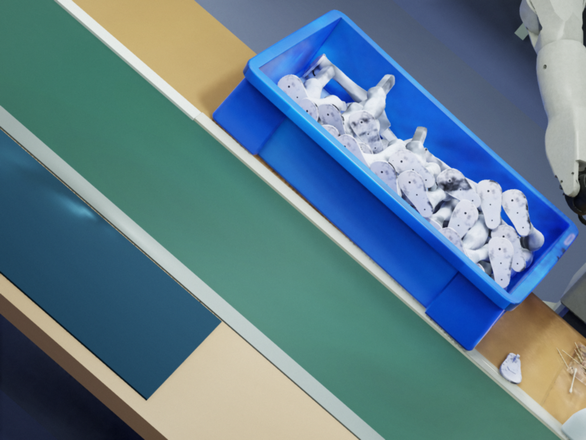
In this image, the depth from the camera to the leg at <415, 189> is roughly 3.80 meters.
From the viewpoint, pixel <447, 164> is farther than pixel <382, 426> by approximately 0.72 meters.
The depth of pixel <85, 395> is 4.24 meters.
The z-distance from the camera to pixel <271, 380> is 3.32 meters.
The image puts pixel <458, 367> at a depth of 3.72 meters.
